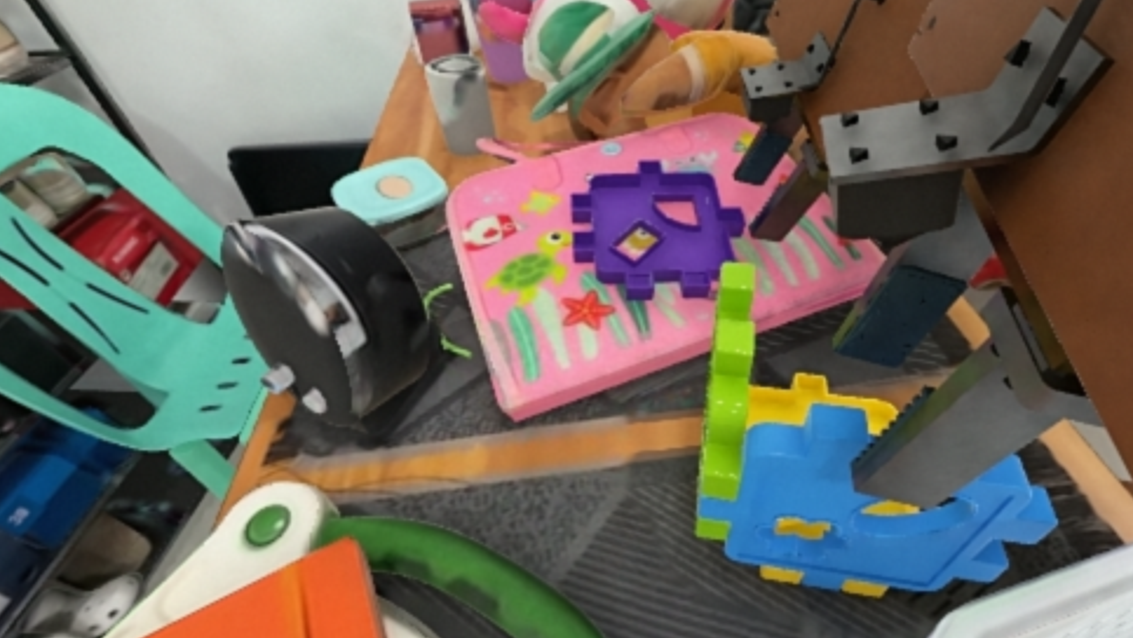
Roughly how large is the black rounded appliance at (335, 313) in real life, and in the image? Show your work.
Actual size: about 13.2 cm
Edges: (298, 211), (379, 431)
Apparent size = sqrt((379 - 298)^2 + (431 - 211)^2) = 234 px
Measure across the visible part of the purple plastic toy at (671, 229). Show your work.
Actual size: about 11.6 cm
Edges: (579, 229), (743, 229)
Apparent size = 743 - 579 = 164 px
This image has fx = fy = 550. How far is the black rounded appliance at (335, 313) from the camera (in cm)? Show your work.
Distance from the camera = focal length * actual size / apparent size = 550 * 13.2 / 234 = 31.0 cm
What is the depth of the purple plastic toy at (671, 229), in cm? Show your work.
Distance from the camera = focal length * actual size / apparent size = 550 * 11.6 / 164 = 38.9 cm
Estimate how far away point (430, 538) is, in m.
0.27
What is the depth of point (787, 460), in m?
0.19
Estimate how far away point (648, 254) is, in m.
0.38
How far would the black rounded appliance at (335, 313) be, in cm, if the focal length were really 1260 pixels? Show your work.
Distance from the camera = focal length * actual size / apparent size = 1260 * 13.2 / 234 = 71.1 cm
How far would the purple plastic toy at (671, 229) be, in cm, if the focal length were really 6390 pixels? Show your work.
Distance from the camera = focal length * actual size / apparent size = 6390 * 11.6 / 164 = 452.0 cm
